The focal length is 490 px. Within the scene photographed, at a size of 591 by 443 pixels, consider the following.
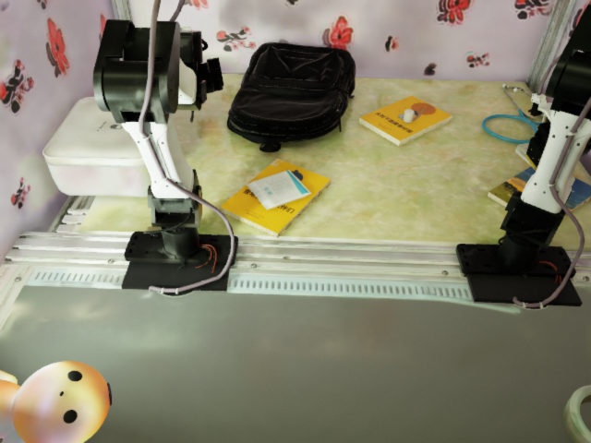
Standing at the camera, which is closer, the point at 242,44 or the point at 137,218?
the point at 137,218

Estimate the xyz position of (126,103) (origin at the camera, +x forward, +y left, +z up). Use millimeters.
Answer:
(602, 207, 144)

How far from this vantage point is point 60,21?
1076 mm

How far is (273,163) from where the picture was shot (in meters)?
1.12

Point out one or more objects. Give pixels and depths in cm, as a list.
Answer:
- yellow book (383, 122): 126.1 cm
- black bag (273, 107): 120.3 cm

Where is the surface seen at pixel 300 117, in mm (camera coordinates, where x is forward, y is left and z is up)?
(1156, -12, 244)

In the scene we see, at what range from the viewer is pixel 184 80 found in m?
0.77

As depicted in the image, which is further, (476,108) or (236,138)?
(476,108)

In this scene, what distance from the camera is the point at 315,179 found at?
42.33 inches

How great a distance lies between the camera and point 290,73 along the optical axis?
133.3cm

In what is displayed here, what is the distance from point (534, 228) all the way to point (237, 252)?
525 mm

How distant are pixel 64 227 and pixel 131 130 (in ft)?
1.44

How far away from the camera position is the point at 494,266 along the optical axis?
2.901 feet

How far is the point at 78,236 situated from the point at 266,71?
26.20 inches

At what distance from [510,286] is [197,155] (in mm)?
728

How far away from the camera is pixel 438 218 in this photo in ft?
3.31

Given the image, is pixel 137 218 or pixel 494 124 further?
pixel 494 124

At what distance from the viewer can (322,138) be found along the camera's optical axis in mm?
1225
